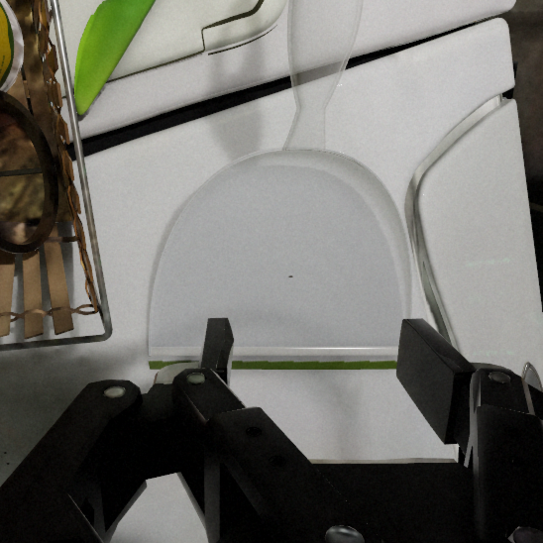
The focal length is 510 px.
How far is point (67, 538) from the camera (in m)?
0.07
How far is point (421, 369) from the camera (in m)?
0.15
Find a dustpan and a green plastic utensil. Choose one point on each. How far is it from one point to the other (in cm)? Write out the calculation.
Dustpan: at (245, 257), depth ≈ 37.3 cm
Green plastic utensil: at (104, 57), depth ≈ 31.0 cm
Difference in the image plane ≈ 14.7 cm
Depth difference = 37.3 - 31.0 = 6.3 cm
Straight-line distance = √(difference in the image plane² + depth difference²) = √(14.7² + 6.3²) = 16.0 cm
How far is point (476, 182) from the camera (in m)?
0.40
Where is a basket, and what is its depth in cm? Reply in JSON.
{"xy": [23, 4], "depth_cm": 29.8}
